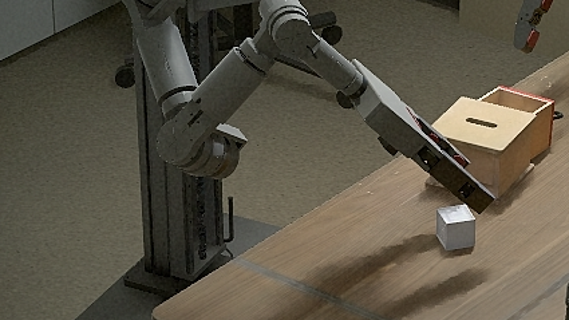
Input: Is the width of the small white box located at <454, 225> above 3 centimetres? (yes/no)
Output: Yes
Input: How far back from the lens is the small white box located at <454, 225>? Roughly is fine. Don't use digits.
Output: Four hundred forty-three centimetres
